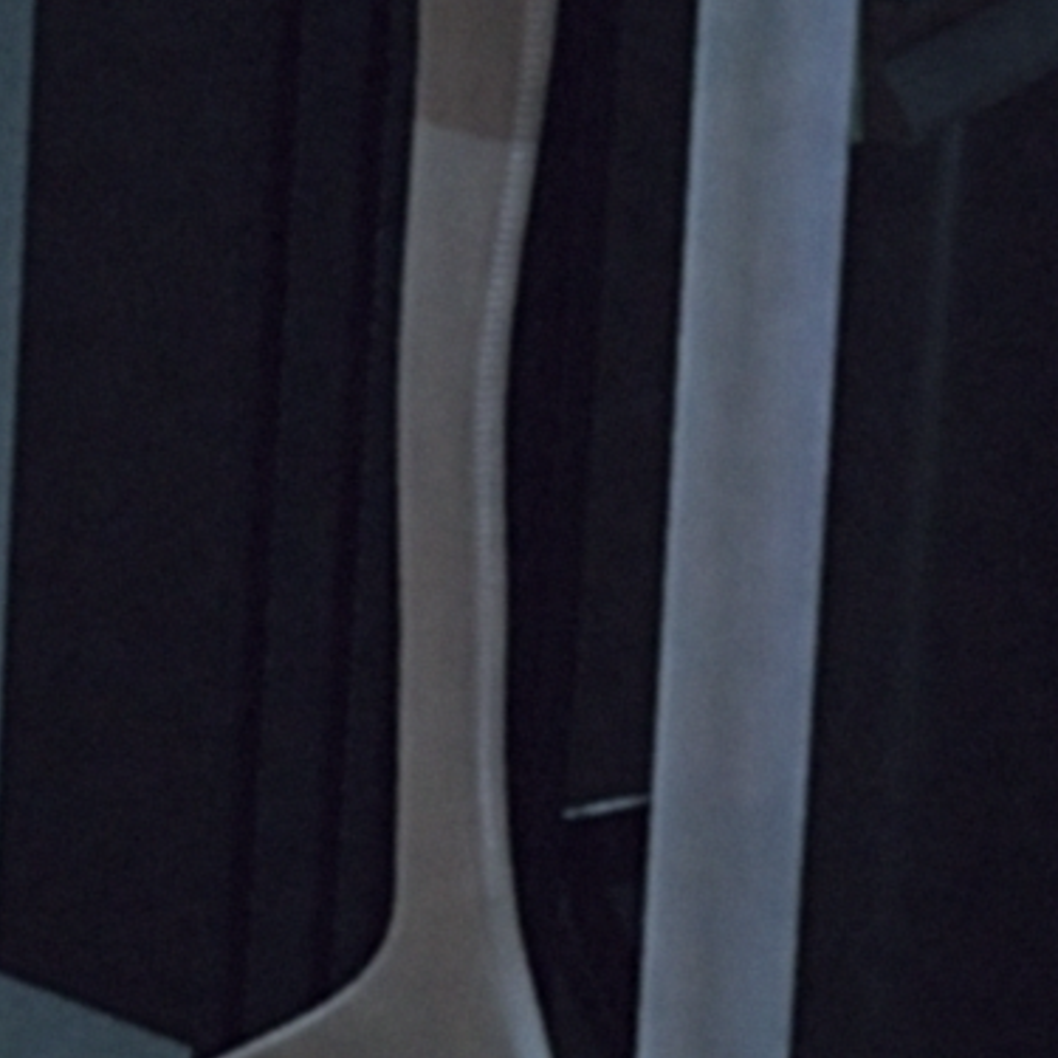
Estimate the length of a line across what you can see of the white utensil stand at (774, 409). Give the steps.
True size ≈ 1.9 cm
Edge pixels: (677, 404), (829, 413)
Apparent size = √((829 − 677)² + (413 − 404)²) = 152 px
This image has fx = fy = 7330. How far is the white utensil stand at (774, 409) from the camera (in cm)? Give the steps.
Distance from the camera = focal length × true size ÷ apparent size = 7330 × 1.9 ÷ 152 = 91.6 cm
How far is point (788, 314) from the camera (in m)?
0.885
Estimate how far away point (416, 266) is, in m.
0.859
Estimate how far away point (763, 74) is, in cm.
87.6
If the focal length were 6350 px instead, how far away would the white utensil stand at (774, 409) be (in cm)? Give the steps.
Distance from the camera = focal length × true size ÷ apparent size = 6350 × 1.9 ÷ 152 = 79.4 cm
